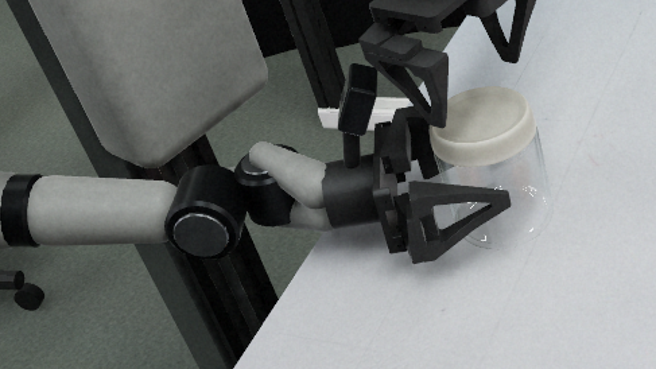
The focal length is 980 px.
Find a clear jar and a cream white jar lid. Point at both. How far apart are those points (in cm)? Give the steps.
Clear jar: at (524, 206), depth ≈ 77.2 cm
Cream white jar lid: at (474, 117), depth ≈ 77.3 cm
Difference across the image ≈ 8.0 cm
Depth difference = 77.3 − 77.2 = 0.1 cm
Distance = √(difference across the image² + depth difference²) = √(8.0² + 0.1²) = 8.0 cm
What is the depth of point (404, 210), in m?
0.80
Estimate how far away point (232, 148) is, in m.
2.33
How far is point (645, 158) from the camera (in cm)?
84.1
